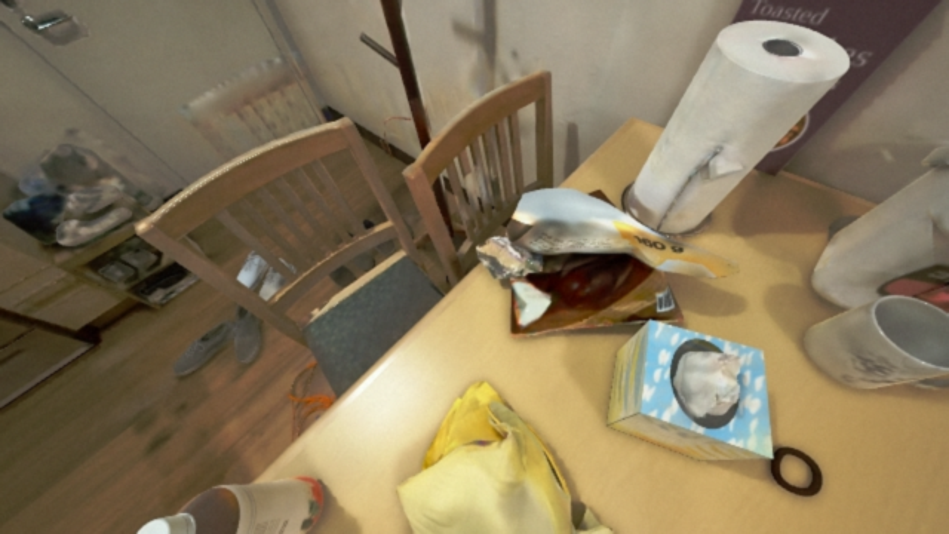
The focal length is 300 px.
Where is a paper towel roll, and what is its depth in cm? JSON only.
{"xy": [779, 61], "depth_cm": 35.1}
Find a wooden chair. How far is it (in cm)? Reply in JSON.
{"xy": [349, 330], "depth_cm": 84.1}
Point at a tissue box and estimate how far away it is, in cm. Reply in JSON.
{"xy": [711, 389], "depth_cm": 28.7}
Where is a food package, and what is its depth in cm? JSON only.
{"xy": [567, 227], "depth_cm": 45.0}
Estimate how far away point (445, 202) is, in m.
1.244
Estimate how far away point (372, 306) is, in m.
0.875
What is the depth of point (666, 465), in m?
0.390
